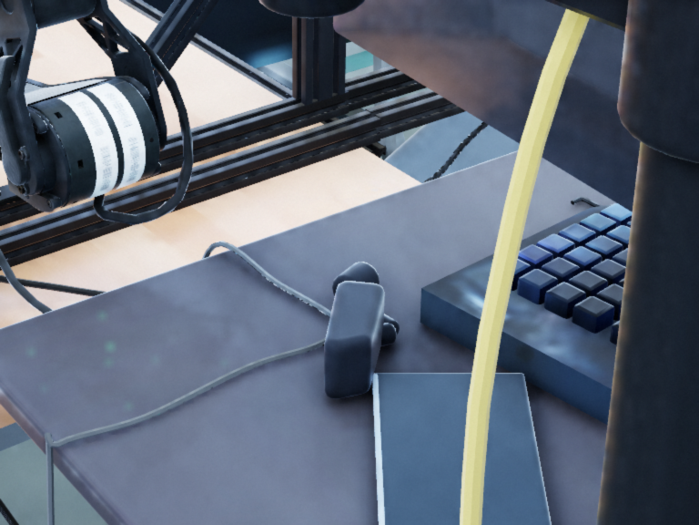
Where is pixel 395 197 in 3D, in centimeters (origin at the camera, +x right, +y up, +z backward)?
(2.9, 4.1, -101.1)

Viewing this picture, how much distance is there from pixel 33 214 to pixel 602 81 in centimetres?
61.2

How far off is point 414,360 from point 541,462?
0.104 meters

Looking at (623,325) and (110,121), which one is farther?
(110,121)

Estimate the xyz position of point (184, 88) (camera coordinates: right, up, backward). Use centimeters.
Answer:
(-14.1, 14.8, -138.3)

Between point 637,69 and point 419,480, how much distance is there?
1.352 ft

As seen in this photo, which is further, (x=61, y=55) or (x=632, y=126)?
(x=61, y=55)

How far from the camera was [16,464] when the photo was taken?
2412 millimetres

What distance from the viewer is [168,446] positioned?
2.604 ft

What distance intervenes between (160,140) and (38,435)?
0.180m

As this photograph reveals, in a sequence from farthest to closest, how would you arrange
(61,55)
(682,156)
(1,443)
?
1. (61,55)
2. (1,443)
3. (682,156)

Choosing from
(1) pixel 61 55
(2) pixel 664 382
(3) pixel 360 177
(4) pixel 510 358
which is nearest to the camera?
(2) pixel 664 382

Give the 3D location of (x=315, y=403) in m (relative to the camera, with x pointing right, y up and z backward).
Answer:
(-0.017, -0.072, -0.825)

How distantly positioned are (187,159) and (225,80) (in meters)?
0.508

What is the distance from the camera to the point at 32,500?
2.341m

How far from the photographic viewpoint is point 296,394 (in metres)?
0.832

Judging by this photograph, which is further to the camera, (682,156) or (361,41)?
(361,41)

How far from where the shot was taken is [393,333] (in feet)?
2.832

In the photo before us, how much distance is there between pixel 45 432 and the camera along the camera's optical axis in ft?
2.636

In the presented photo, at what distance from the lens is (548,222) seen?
986 millimetres

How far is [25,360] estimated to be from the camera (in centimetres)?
85.5

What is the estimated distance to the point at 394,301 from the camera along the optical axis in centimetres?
90.8

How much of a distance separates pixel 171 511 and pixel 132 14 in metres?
0.854
